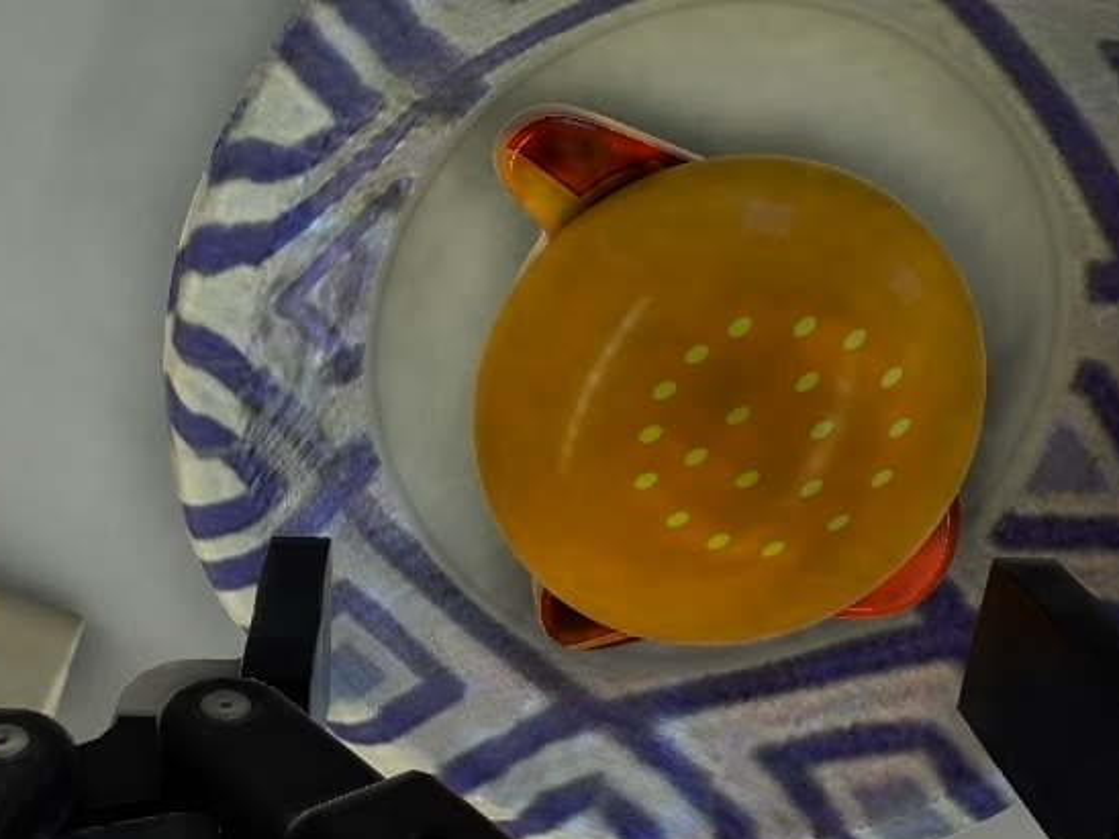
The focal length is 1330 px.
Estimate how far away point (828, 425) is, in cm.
17.3
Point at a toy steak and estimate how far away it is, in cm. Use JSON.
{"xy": [582, 170], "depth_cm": 17.7}
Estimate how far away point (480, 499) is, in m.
0.21
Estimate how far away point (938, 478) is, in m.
0.18
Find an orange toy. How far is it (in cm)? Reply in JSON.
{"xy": [662, 486], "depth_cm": 17.8}
